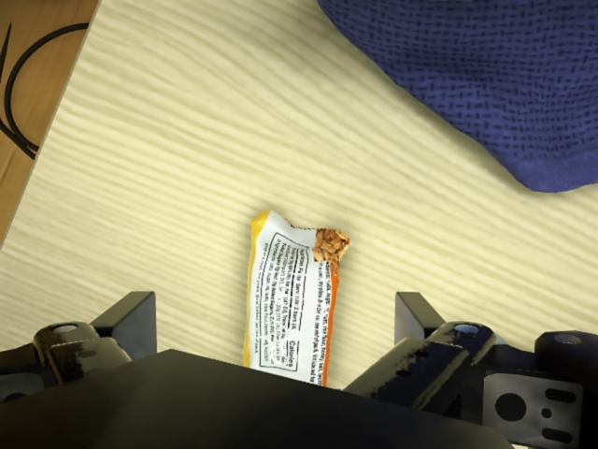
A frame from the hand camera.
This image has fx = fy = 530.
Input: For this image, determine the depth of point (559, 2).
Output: About 223 millimetres.
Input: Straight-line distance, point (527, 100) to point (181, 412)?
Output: About 254 millimetres.
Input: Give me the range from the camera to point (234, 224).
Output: About 263 millimetres.
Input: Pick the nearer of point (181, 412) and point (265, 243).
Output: Point (181, 412).
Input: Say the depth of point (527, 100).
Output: About 244 millimetres.
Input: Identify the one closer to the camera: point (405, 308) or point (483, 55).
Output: Point (405, 308).
